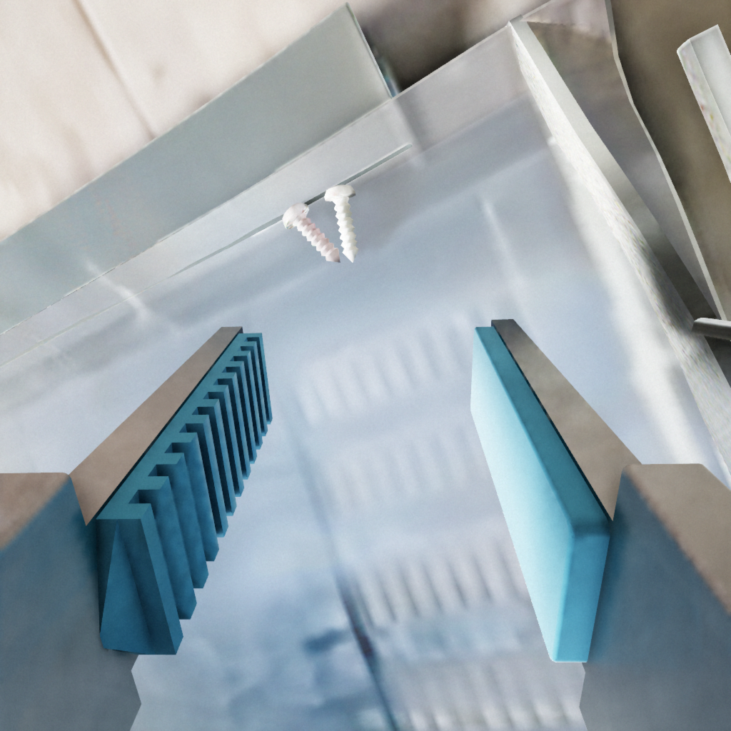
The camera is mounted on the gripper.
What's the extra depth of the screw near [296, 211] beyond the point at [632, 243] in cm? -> 3.4 centimeters
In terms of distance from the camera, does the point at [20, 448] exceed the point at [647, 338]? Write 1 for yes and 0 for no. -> 1
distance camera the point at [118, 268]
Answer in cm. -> 14.1 centimeters
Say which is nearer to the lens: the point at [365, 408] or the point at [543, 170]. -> the point at [543, 170]
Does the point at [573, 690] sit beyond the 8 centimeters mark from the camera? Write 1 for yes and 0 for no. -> 1
